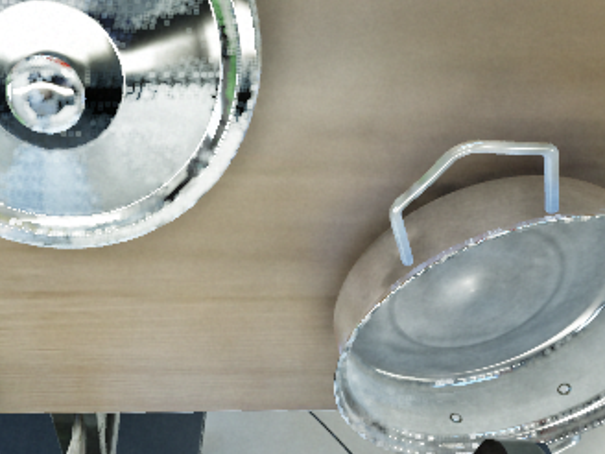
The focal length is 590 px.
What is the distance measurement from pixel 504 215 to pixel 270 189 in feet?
0.19

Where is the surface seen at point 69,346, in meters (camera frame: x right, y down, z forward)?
(-0.080, 0.041, 0.189)

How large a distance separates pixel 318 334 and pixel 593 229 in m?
0.08

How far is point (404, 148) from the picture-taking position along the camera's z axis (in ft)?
0.56

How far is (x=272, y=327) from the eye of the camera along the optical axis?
20.1cm

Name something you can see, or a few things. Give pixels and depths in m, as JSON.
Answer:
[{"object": "steel pot lid", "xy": [72, 65], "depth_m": 0.133}]

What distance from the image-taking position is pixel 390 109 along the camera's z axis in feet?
0.53

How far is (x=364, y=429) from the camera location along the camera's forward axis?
0.19 meters

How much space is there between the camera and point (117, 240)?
6.41 inches

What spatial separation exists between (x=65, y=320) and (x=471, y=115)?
0.13m

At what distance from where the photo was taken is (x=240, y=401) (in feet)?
0.73

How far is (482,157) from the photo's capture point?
0.582 ft

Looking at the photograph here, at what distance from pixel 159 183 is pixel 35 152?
3.4cm

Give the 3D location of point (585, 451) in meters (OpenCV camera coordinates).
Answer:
(0.725, 0.609, 1.728)

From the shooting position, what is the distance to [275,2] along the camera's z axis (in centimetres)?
14.1
